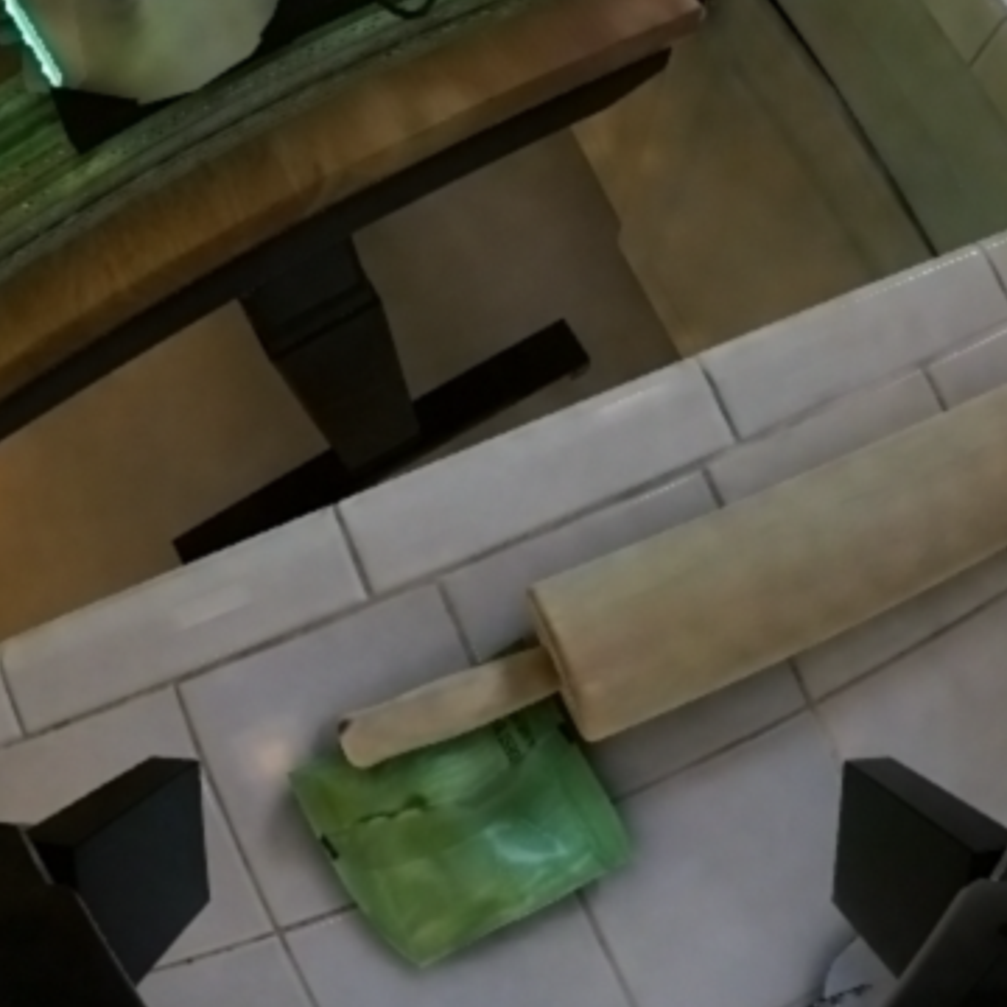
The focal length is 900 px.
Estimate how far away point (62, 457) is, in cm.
126.0
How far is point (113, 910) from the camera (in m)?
0.08
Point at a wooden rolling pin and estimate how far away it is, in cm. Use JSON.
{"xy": [709, 580], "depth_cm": 28.0}
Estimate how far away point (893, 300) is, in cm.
36.8
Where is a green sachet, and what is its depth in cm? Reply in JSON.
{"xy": [434, 860], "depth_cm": 29.2}
